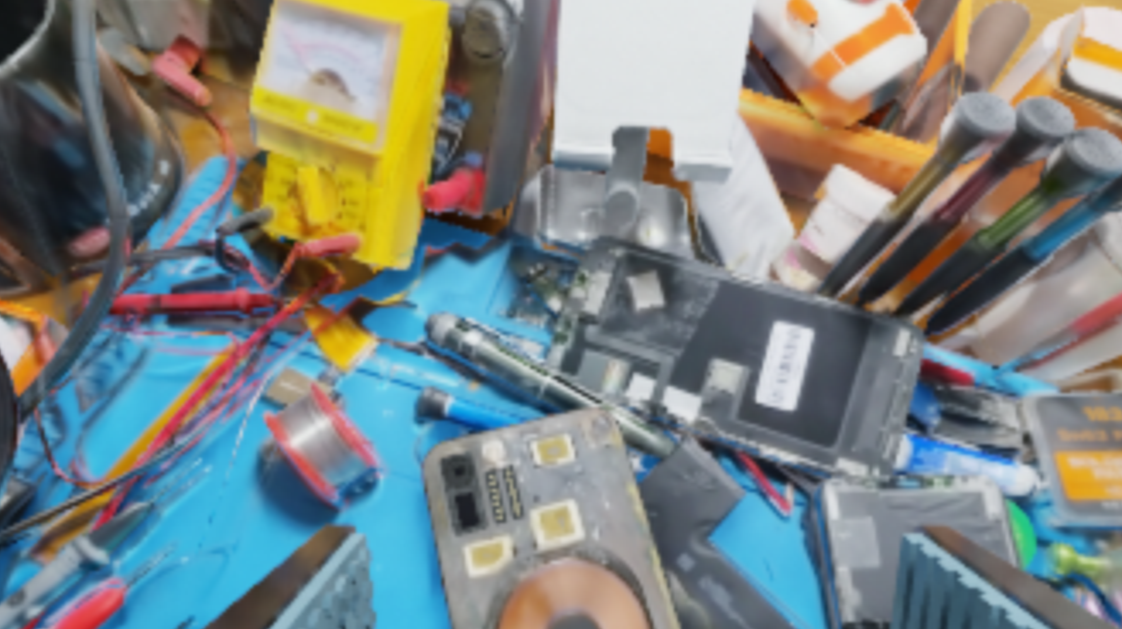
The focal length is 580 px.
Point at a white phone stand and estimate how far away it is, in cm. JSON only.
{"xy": [648, 49], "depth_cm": 17.8}
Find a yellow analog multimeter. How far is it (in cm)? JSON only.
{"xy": [374, 52], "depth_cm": 19.1}
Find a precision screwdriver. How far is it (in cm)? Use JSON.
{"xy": [1003, 275], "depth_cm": 19.9}
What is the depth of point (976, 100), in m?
0.156
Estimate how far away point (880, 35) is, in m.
0.223
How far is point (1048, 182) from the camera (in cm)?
16.1
